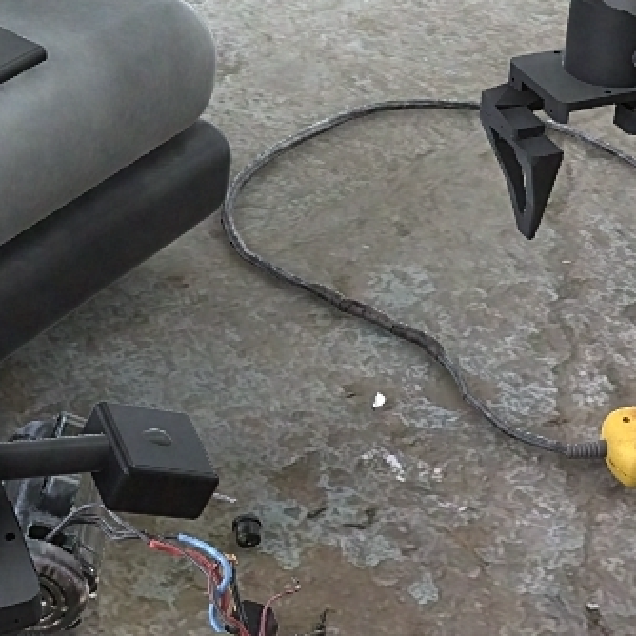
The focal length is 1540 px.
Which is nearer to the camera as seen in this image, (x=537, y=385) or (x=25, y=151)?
(x=25, y=151)

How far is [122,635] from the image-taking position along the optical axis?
0.794 meters

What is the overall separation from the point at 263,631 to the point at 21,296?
0.236 m

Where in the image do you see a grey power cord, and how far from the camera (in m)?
[261,160], 1.160 m

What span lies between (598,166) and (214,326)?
0.385 m

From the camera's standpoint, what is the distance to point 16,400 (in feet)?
3.037

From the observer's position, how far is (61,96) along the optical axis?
84.4 cm

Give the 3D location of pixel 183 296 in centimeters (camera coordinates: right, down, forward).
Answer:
(-9.0, -1.5, 102.9)

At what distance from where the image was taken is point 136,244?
3.071 feet

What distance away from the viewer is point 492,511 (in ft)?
2.969

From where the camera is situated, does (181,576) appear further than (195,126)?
No

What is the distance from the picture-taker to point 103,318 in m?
0.999

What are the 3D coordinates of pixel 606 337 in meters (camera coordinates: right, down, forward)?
(0.196, 0.014, 1.054)

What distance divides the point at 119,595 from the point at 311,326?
0.889 feet

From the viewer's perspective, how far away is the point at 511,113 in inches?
35.34

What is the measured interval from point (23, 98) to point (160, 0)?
0.138 metres

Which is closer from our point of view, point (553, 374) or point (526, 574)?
point (526, 574)

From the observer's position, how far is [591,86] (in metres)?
0.876
